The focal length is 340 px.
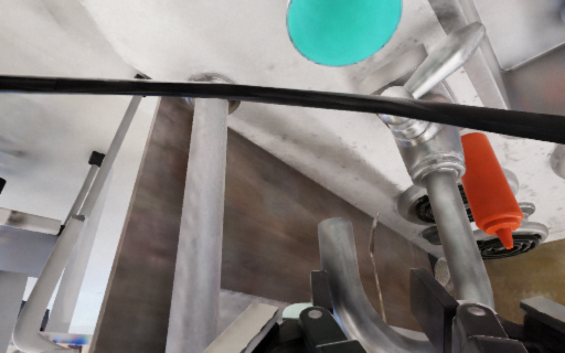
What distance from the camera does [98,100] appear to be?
1.031 m

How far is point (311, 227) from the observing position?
33.9cm

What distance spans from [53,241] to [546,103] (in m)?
0.875

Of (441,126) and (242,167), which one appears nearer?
(441,126)

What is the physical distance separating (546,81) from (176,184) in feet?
1.111

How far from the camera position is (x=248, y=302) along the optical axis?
8.15 inches

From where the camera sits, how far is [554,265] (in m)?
0.545

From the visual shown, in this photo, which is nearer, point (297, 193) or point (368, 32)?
point (368, 32)

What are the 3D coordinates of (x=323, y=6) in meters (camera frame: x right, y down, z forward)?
(0.022, -0.089, 0.177)

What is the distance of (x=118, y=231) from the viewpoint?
1.871m

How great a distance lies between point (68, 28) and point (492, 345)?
1.018 metres

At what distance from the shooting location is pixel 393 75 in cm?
23.4

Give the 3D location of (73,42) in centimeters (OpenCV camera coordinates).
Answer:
(-53.0, -34.0, 85.7)

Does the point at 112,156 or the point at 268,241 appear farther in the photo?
the point at 112,156

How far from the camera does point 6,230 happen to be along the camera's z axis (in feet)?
2.224

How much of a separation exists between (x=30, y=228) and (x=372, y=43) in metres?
0.759

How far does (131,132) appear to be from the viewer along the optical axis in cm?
116.3
